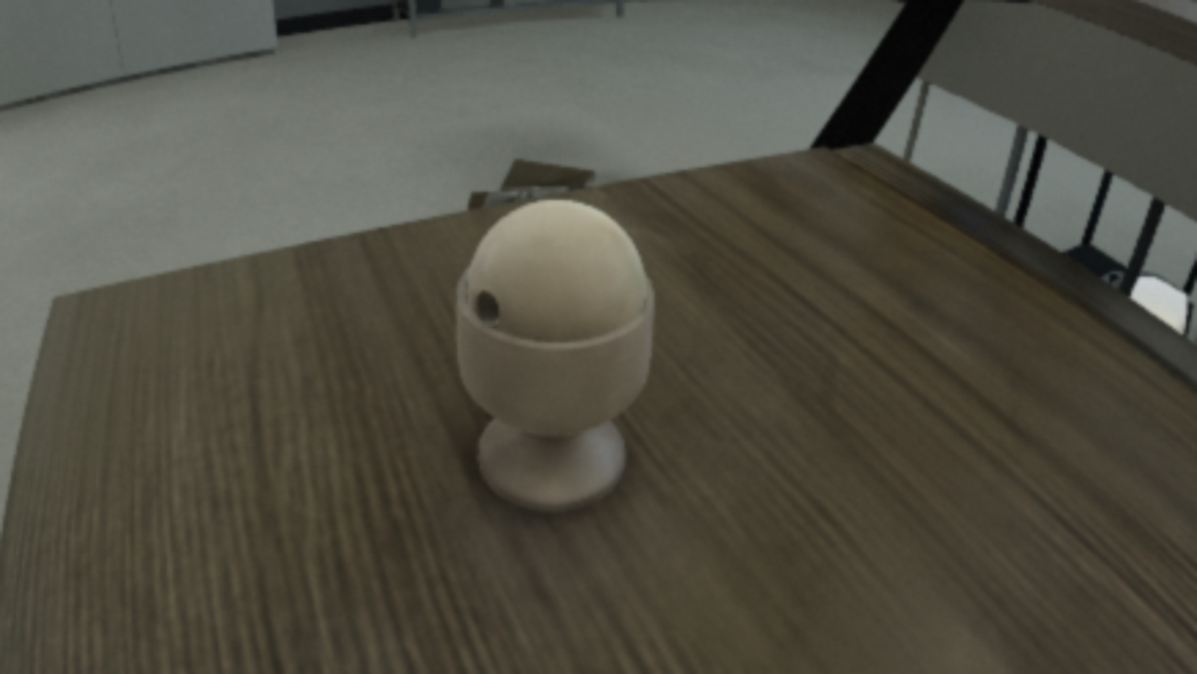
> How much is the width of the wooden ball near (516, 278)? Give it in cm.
3.8 centimeters
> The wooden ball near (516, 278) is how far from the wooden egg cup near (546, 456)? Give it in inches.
2.3 inches
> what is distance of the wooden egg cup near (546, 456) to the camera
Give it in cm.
18.7 centimeters
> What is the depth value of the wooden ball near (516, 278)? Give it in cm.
15.4 centimeters
